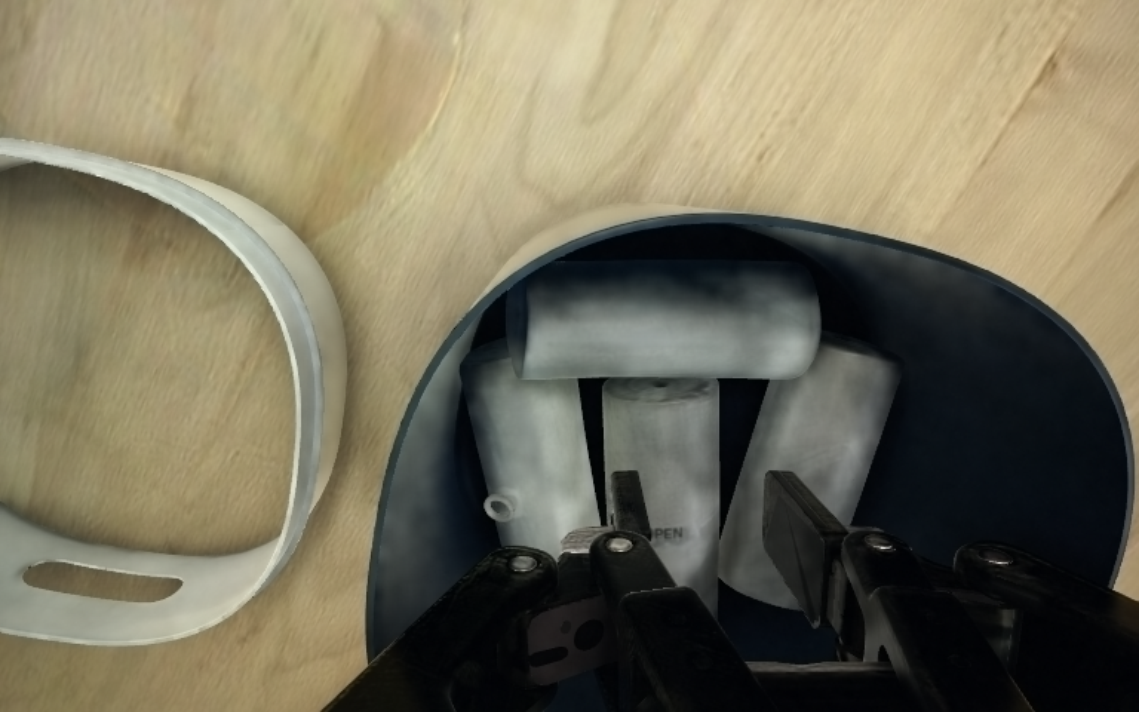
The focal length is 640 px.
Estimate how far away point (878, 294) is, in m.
0.17
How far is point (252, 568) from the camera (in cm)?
19.7
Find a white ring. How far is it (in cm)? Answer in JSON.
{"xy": [301, 278], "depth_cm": 17.2}
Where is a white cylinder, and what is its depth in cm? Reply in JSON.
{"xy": [727, 318], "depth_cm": 15.9}
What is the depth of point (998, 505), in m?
0.14
